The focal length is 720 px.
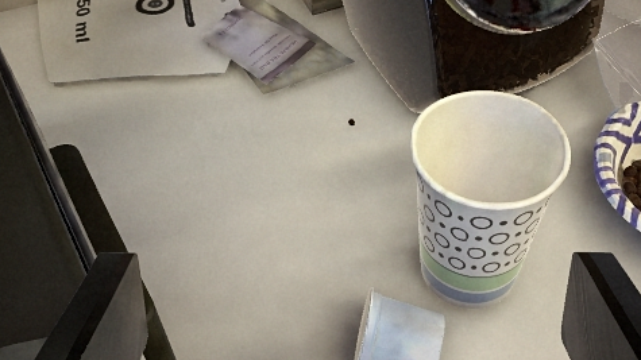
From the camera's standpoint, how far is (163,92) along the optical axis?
594 millimetres

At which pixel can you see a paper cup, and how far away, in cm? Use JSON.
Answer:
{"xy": [505, 162], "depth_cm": 43.4}

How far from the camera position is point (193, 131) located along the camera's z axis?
56.2 centimetres

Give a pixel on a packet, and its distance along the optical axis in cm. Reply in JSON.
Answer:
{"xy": [305, 66], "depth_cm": 60.1}

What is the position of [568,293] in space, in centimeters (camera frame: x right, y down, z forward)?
(5.0, 2.3, 14.3)

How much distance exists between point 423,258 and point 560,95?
0.700 ft

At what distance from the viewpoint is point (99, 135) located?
565 millimetres

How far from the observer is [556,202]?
498 millimetres

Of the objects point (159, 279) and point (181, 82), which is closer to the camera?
point (159, 279)

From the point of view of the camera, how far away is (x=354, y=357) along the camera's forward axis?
0.43m

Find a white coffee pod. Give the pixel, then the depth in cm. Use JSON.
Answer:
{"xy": [408, 333], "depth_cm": 39.3}

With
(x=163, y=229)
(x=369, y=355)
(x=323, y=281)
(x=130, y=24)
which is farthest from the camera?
(x=130, y=24)

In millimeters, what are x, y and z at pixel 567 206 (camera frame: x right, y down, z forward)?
(171, 19, 495)

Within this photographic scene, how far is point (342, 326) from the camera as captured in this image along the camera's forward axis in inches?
17.44

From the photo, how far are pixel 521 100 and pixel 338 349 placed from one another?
0.596 feet

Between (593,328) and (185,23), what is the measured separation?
56.0 cm

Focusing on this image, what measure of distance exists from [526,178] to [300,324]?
16.4 centimetres

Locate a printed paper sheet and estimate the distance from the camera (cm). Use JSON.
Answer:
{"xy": [151, 12], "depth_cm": 64.8}

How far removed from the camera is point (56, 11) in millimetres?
660

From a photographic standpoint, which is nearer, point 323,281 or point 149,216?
point 323,281

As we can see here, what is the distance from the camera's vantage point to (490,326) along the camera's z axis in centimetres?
43.7
